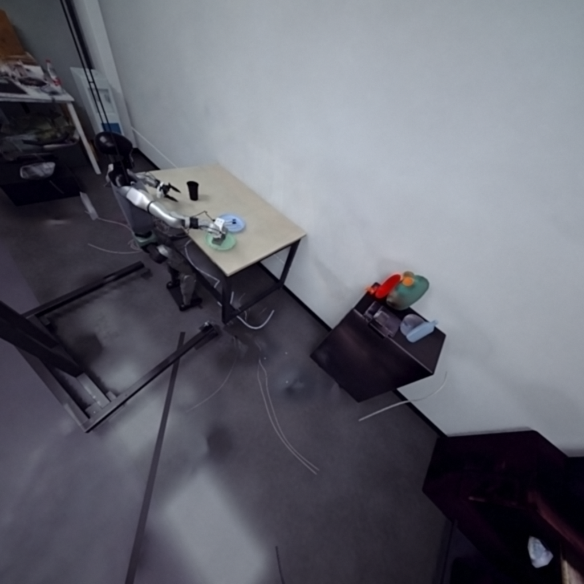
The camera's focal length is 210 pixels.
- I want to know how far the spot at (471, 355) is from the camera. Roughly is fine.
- Around 1.3 m.
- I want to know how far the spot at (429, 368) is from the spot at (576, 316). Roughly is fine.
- Around 0.6 m.
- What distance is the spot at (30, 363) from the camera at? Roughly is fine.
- Around 1.3 m.
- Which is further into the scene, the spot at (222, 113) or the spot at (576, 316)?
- The spot at (222, 113).
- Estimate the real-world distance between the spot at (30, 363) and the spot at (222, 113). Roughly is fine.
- Around 2.2 m.
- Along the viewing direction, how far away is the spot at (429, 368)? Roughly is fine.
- Around 1.2 m.
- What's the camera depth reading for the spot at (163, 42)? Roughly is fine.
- Around 1.8 m.
